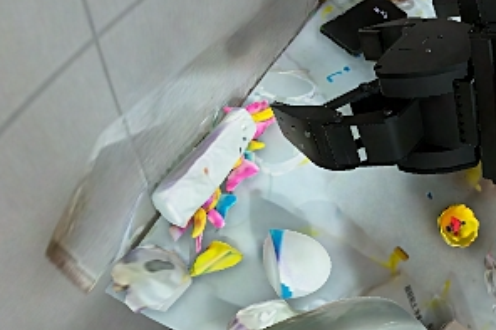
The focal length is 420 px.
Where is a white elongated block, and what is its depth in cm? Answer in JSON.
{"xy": [201, 170], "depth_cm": 44.7}
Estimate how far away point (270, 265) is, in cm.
39.4
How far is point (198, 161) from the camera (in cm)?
44.6
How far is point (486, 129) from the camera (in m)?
0.202
